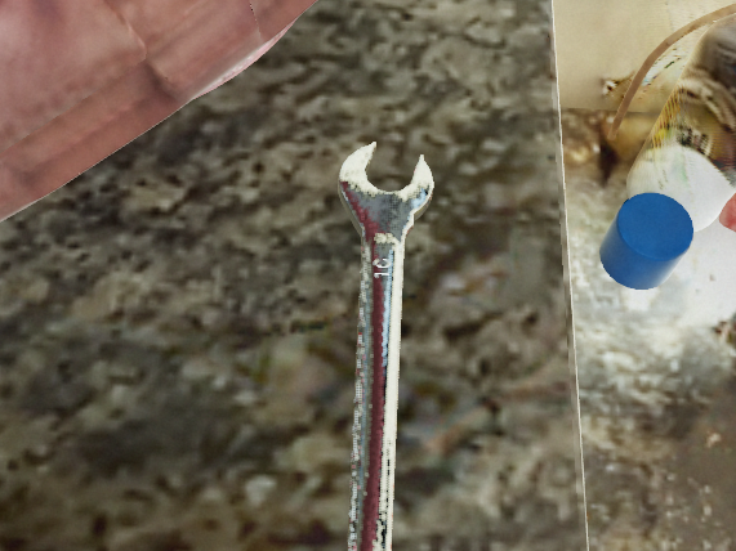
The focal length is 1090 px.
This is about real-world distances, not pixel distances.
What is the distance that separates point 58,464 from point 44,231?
71mm

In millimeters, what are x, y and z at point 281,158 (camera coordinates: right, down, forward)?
(-26, -36, 335)

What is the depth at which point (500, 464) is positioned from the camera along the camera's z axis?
296 mm

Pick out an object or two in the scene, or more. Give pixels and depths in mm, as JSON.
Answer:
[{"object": "silver wrench", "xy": [377, 231], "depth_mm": 265}]

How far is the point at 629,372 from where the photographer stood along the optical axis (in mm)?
1111

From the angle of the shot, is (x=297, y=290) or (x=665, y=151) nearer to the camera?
(x=297, y=290)

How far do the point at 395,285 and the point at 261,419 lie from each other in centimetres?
6.5

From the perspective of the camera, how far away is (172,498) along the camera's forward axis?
11.28 inches

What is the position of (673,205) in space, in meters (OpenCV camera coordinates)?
(0.310, -0.071, 1.118)

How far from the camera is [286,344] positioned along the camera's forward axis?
0.31 meters

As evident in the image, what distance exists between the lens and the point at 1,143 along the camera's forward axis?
0.277 feet

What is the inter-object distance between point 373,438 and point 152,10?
16.3 centimetres

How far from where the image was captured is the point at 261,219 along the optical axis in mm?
325

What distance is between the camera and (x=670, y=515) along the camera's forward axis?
104.9 centimetres

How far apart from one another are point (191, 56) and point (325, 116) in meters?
0.26

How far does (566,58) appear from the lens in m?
1.17

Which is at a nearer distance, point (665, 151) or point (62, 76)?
point (62, 76)

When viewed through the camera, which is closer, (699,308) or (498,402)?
(498,402)
